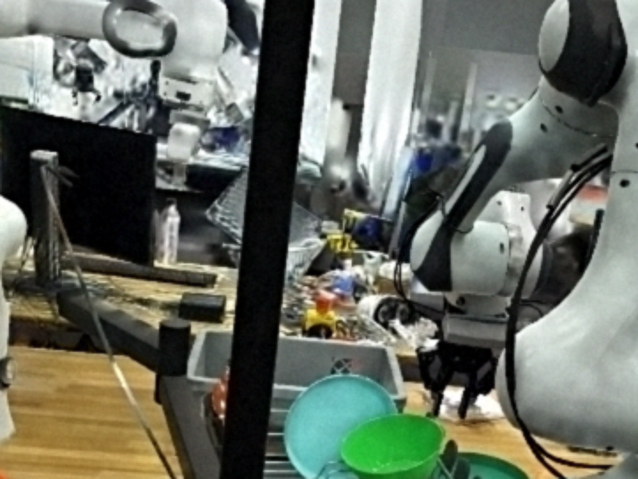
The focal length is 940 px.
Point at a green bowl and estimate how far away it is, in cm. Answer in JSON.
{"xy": [405, 462], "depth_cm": 147.8}
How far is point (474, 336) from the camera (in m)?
1.252
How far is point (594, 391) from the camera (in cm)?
79.6
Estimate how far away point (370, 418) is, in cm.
149.8
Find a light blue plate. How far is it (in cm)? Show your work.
Pixel: (320, 440)
Endpoints: (286, 454), (374, 382)
Size in pixels = √((374 − 286)² + (454 − 382)²) = 114 px
Real size ≈ 17.6 cm
Depth = focal length × real size / size in pixels = 940 × 17.6 / 114 = 145.1 cm
